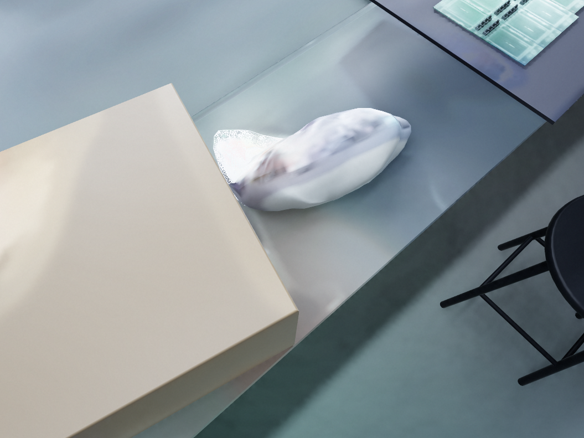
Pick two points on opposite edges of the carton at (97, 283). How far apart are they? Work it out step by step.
Real size ≈ 23.6 cm
Edge pixels: (38, 136), (154, 424)
Size in the image = √((154 - 38)² + (424 - 136)²) = 310 px
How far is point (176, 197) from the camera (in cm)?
27.7
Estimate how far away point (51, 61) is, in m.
0.571
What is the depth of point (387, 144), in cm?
41.0
